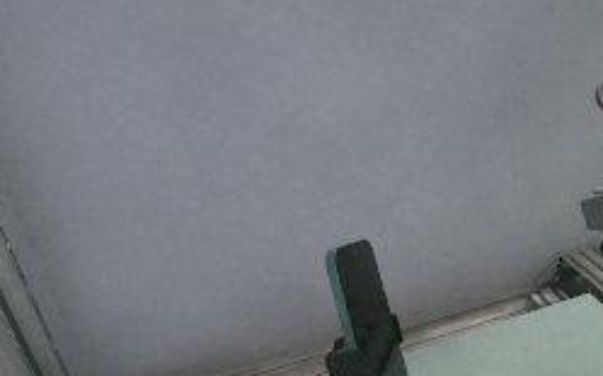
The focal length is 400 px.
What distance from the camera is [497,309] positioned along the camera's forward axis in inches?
24.37

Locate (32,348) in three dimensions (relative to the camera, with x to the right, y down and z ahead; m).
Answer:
(-0.241, 0.151, 0.485)

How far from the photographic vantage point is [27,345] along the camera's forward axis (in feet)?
1.608

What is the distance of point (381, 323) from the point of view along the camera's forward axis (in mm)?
310

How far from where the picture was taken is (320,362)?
0.592 metres

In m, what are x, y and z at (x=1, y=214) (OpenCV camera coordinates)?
(-0.249, 0.018, 0.438)

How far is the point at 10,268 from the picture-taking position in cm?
44.4

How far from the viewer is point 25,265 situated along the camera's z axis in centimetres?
46.9

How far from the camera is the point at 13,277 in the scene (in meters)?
0.447

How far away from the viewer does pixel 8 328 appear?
0.471 m

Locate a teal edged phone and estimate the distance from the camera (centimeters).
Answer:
(366, 309), 29.9 centimeters
